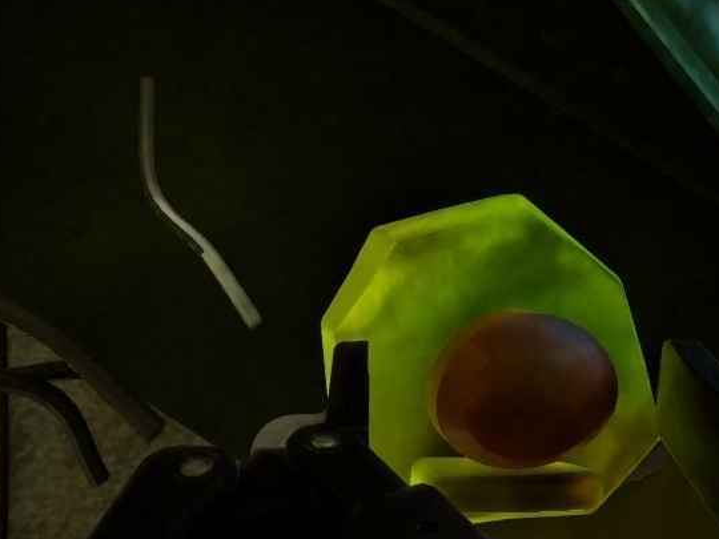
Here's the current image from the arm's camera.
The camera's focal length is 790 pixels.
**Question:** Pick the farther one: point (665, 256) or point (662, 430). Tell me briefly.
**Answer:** Of point (665, 256) and point (662, 430), the camera is farther from point (665, 256).

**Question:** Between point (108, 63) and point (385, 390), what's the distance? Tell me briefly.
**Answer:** Between point (108, 63) and point (385, 390), the distance is 14.4 cm.

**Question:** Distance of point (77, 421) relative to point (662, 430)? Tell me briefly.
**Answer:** The vector from point (662, 430) to point (77, 421) has a length of 15.1 cm.

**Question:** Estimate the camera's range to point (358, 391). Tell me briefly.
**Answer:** In this image, the depth of point (358, 391) is roughly 13.8 cm.

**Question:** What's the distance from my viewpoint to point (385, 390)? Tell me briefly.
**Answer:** The depth of point (385, 390) is 18.4 cm.

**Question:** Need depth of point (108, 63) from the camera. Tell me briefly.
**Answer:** From where the picture was taken, point (108, 63) is about 25.2 cm away.

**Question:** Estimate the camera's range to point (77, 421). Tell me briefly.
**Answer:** Along the camera's viewing axis, point (77, 421) is 22.0 cm out.

